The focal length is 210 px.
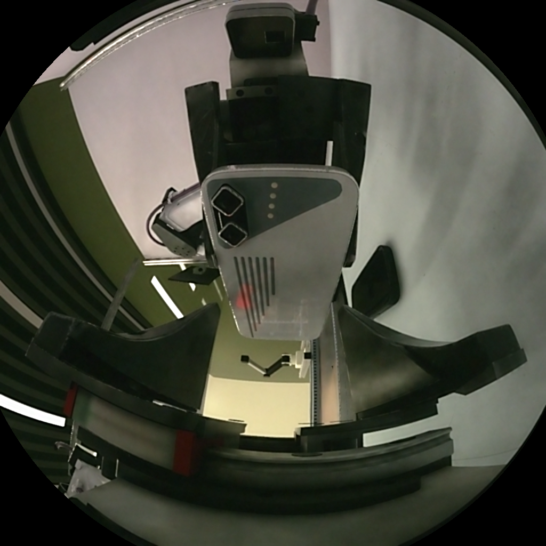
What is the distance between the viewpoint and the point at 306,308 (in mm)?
143

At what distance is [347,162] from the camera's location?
0.346 feet

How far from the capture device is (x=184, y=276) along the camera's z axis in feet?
3.097

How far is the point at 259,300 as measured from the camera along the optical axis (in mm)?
140

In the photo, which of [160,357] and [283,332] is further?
[283,332]

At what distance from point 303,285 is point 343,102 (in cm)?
11.9

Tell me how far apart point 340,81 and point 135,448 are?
0.176m

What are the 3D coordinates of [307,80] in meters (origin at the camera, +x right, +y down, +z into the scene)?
(0.023, -0.125, 0.095)

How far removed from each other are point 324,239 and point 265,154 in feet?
0.286

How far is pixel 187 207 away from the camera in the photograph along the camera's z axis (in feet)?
1.020

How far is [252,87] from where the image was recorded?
4.12 inches

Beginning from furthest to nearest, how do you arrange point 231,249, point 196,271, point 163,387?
1. point 196,271
2. point 231,249
3. point 163,387

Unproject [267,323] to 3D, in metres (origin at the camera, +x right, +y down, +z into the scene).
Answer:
(-0.004, 0.039, 0.161)

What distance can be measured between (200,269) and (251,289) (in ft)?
3.109

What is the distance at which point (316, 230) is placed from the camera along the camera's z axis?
0.316 ft

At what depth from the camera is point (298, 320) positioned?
0.155 metres

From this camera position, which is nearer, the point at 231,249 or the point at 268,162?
the point at 231,249
